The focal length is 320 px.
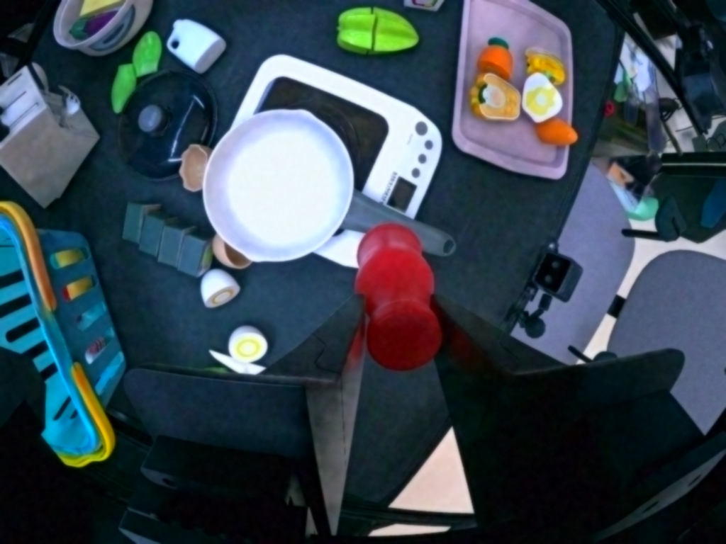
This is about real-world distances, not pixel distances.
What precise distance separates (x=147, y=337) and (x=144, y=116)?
23.7 centimetres

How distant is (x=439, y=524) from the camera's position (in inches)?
16.45

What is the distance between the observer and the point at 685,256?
1.834 ft

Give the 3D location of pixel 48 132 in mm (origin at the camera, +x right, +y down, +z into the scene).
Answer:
(-278, -124, 171)

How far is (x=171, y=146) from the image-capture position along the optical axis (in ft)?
0.839

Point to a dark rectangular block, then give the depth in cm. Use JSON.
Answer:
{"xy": [166, 255], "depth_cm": 25.8}

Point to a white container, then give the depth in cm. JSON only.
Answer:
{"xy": [193, 41], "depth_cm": 22.1}

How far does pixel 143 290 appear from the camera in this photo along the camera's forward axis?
0.297m

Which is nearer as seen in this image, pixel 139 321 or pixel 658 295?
pixel 139 321

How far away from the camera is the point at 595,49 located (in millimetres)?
286

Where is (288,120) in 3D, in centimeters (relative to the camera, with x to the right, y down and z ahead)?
(-5.9, -12.0, 23.4)

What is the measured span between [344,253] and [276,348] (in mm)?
132

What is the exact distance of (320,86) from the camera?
24.4 cm

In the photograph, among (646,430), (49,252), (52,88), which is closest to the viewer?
(646,430)

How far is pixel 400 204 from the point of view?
0.925 ft

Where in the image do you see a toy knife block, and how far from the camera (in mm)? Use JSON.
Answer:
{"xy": [36, 151], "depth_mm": 172}

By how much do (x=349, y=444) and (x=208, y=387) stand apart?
5.5cm

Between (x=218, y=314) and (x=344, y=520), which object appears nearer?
(x=218, y=314)

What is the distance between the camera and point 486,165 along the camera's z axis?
12.17 inches

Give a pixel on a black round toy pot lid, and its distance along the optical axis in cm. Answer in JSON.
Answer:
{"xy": [147, 146], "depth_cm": 25.1}

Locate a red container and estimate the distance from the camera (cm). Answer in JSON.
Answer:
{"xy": [381, 276], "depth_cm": 10.4}

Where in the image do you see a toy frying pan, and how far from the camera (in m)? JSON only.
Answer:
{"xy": [260, 206], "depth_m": 0.258}

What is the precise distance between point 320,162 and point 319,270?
0.108 metres
